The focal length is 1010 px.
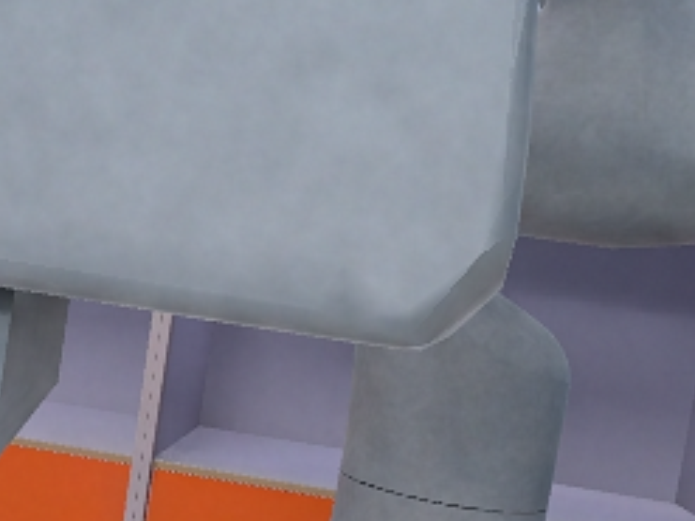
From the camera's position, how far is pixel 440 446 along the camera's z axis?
487 millimetres

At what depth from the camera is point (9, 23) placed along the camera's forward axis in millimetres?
103

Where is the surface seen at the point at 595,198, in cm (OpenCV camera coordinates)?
(11.5, -2.7, 50.3)

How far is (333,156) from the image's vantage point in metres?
0.10

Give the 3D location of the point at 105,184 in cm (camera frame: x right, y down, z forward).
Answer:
(-2.5, -0.7, 10.1)

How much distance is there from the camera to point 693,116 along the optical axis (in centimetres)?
49.0

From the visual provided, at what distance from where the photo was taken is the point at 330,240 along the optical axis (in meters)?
0.10

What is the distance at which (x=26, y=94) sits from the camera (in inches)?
4.02

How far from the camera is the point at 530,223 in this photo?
0.53m

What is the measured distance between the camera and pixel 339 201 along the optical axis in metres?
0.10

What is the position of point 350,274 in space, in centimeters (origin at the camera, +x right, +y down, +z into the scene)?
(0.0, 0.2, 10.0)

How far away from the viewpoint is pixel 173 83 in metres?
0.10
